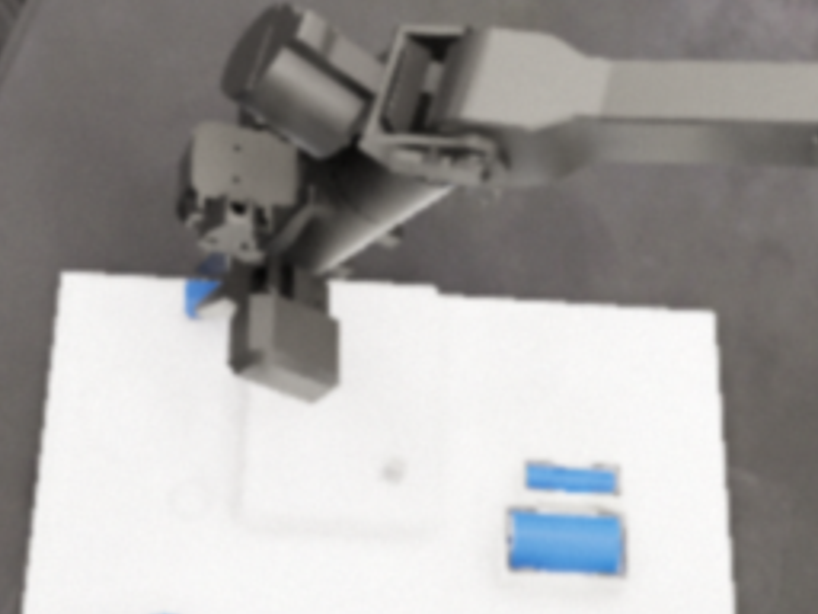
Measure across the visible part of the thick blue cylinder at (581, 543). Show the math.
Real size ≈ 6.1 cm
Endpoints: (511, 540), (622, 546)
Size in pixels = √((622 − 511)² + (546 − 540)²) = 111 px
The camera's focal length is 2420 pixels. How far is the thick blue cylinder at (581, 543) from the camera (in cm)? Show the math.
Depth = focal length × real size / size in pixels = 2420 × 6.1 / 111 = 133.0 cm
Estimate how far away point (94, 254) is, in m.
1.425
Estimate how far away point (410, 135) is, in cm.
119.5
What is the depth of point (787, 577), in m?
1.348
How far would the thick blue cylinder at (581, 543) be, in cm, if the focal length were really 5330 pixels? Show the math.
Depth = focal length × real size / size in pixels = 5330 × 6.1 / 111 = 292.9 cm
